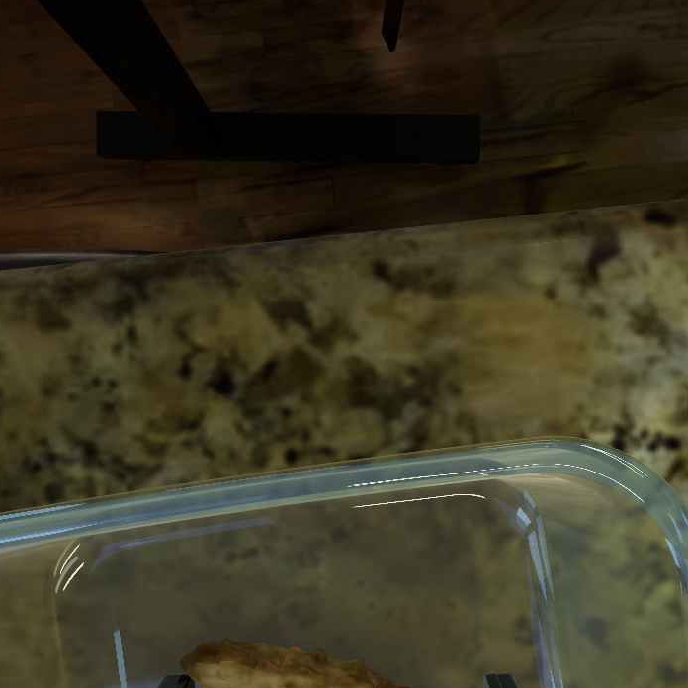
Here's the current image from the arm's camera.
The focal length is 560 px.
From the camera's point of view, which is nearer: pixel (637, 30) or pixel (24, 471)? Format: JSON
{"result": "pixel (24, 471)"}
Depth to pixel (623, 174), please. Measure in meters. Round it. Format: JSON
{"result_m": 1.06}
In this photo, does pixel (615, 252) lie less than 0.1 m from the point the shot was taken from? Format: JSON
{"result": false}
